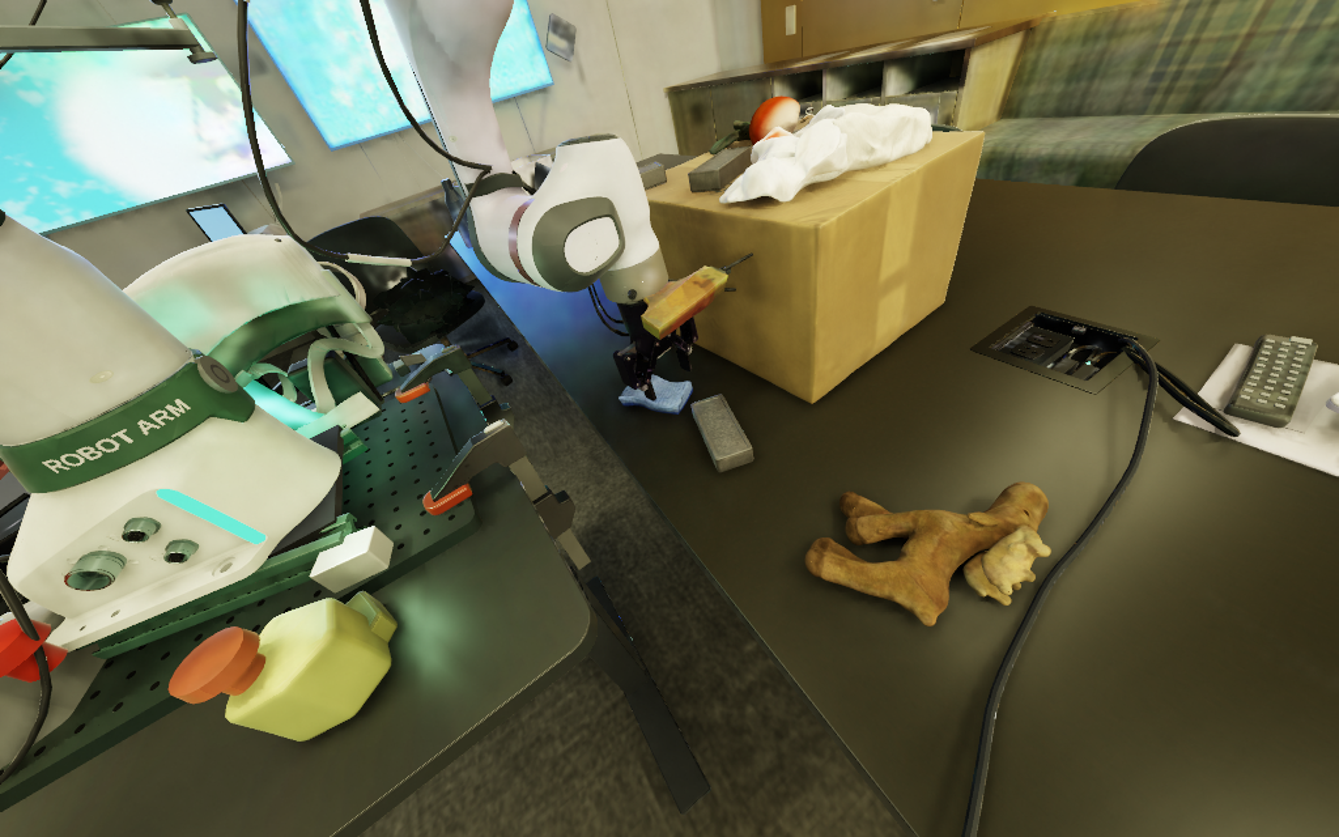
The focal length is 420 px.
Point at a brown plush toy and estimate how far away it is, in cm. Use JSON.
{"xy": [934, 559], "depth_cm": 37.9}
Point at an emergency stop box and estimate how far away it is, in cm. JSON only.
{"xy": [290, 676], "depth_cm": 24.5}
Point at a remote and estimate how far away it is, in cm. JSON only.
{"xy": [1280, 361], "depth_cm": 48.3}
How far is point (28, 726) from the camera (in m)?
0.297
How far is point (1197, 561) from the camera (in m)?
0.378
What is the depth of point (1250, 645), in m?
0.329
